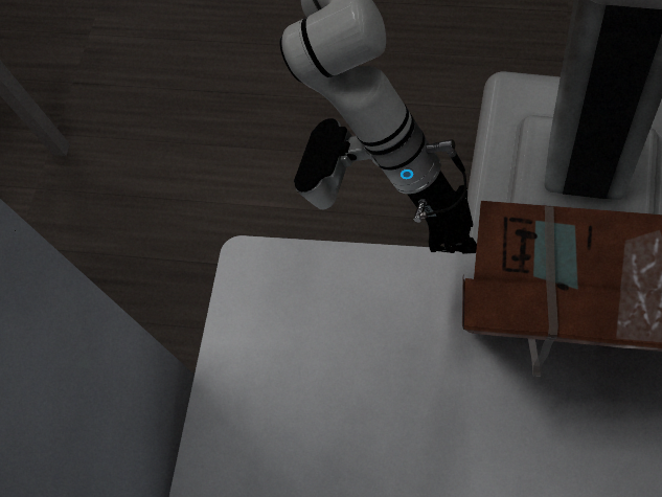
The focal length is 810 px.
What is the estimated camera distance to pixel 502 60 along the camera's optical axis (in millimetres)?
2238

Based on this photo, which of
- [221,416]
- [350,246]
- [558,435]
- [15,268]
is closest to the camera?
[15,268]

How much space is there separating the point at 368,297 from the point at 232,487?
1.077 feet

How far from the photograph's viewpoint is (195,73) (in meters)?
2.373

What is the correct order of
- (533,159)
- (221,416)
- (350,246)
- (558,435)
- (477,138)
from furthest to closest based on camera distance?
(477,138) → (533,159) → (350,246) → (221,416) → (558,435)

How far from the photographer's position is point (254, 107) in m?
2.293

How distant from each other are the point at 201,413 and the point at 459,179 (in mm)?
1148

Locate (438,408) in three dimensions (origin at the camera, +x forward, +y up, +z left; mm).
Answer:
(1114, -224, -150)

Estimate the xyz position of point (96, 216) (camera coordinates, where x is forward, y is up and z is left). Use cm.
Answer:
(221.8, 8.6, 62.0)

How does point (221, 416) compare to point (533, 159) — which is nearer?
point (221, 416)

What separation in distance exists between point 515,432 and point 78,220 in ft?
4.915

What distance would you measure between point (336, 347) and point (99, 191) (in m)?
1.279

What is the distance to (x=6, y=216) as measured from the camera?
0.800 metres

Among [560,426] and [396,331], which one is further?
[396,331]

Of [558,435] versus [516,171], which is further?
[516,171]

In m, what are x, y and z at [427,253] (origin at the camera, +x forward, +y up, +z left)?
(1.216, -0.008, -0.146)

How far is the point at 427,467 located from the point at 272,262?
390 mm

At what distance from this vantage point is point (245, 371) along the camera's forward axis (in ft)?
3.877

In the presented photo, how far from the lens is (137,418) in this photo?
1070mm

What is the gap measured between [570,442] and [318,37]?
66.2 cm

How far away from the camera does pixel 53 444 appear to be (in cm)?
84.5

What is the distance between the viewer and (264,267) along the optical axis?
1248 mm

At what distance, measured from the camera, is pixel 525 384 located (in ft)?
3.637
